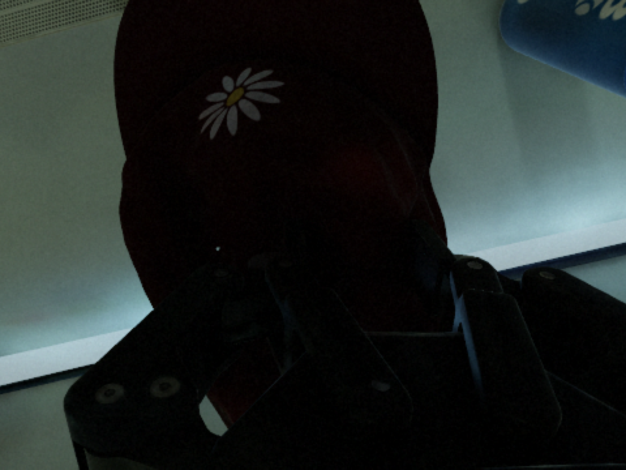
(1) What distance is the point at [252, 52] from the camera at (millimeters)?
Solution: 216 millimeters.
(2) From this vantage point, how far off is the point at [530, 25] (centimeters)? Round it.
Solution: 37 centimeters.
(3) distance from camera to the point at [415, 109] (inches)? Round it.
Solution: Somewhere near 9 inches.
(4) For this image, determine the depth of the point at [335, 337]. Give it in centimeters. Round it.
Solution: Somewhere near 9 centimeters.
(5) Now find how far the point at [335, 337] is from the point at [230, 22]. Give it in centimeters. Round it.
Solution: Somewhere around 18 centimeters.
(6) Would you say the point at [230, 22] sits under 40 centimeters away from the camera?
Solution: yes
